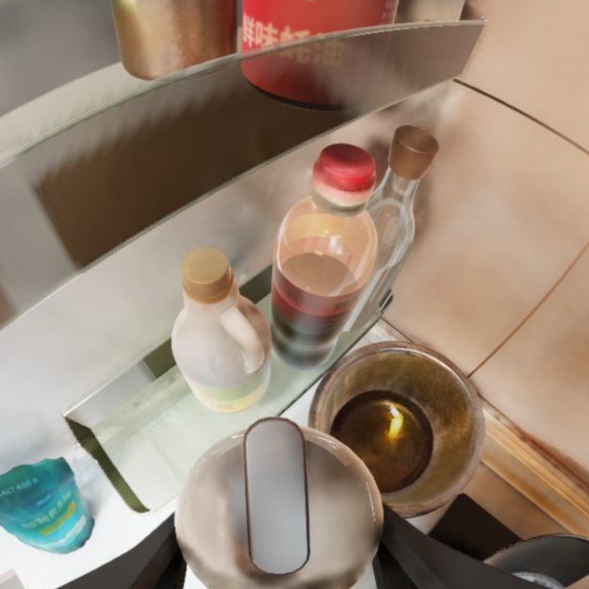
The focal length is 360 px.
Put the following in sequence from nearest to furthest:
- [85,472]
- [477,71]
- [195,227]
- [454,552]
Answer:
[454,552] → [477,71] → [195,227] → [85,472]

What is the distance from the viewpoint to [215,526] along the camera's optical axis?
0.079m

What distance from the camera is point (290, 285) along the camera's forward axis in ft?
0.792

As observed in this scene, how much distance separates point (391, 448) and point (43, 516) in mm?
409

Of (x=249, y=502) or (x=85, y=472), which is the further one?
(x=85, y=472)

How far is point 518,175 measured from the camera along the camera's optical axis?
0.216 meters

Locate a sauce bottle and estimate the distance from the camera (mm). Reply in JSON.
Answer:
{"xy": [317, 243], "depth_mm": 213}

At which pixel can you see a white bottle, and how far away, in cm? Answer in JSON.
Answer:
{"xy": [208, 336], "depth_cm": 23.8}

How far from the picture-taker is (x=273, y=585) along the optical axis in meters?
0.074

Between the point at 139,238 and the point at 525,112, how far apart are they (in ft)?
0.936

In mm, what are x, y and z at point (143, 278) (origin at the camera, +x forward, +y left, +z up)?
(266, 119, 12)

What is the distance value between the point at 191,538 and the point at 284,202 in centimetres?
30.6

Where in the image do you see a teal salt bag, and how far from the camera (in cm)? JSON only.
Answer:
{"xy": [51, 494], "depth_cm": 26.6}

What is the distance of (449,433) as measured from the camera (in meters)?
0.394

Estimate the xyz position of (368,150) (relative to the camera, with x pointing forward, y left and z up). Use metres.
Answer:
(0.306, -0.070, 0.131)

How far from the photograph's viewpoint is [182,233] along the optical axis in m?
0.267

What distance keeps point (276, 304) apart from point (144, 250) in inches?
4.40

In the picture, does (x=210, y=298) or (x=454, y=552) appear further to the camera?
(x=210, y=298)

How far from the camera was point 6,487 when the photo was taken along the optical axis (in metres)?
0.222

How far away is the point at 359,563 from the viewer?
0.084 metres
